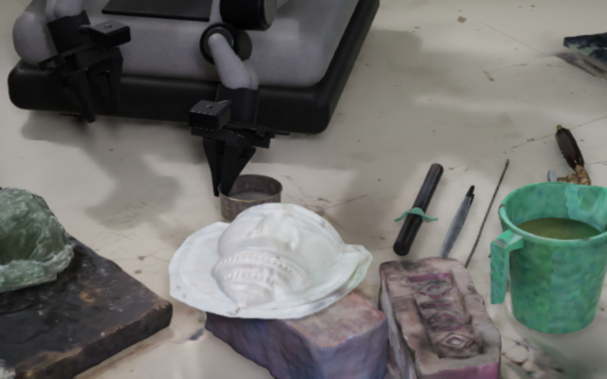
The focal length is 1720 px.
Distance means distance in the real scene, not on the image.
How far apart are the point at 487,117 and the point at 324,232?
0.615m

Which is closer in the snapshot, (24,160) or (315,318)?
(315,318)

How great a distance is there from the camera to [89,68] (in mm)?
2379

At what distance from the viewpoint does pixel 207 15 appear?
97.55 inches

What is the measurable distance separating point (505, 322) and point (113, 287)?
0.488 meters

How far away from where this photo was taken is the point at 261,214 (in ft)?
6.842

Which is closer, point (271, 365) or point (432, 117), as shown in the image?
point (271, 365)

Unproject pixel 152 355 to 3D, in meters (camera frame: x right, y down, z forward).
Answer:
(-0.182, 0.200, 2.062)

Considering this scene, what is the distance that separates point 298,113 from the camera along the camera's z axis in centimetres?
246.5

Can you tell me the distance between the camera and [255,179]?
2291 mm

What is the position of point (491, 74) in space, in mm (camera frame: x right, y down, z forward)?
(302, -185, 2755)

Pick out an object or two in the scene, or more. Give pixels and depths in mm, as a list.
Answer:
- white mold shell (311, 262): 2047 mm
- black tube (406, 237): 2259 mm

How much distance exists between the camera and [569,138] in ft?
8.184

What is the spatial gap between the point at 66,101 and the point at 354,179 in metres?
0.446

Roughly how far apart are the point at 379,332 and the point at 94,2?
2.710 ft

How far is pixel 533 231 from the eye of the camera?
211.6cm

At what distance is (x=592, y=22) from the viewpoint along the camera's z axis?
2937 mm

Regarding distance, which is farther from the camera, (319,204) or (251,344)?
(319,204)
